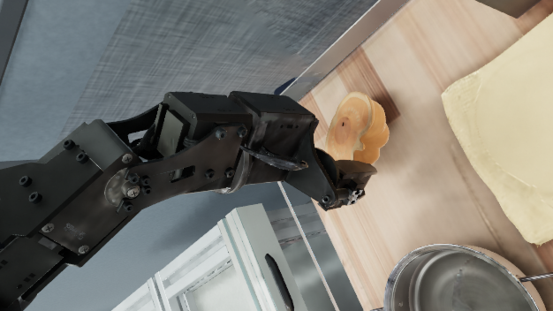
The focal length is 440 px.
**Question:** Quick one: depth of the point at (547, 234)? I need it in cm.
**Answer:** about 24.9 cm

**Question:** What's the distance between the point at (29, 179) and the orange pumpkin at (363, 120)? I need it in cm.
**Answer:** about 20.4 cm

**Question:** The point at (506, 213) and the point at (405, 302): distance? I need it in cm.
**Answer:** about 9.6 cm

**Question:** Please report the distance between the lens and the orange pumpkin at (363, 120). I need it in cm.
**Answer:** about 30.3 cm

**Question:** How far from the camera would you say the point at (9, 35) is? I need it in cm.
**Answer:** about 25.3 cm

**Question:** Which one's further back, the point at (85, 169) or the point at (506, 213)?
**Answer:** the point at (506, 213)

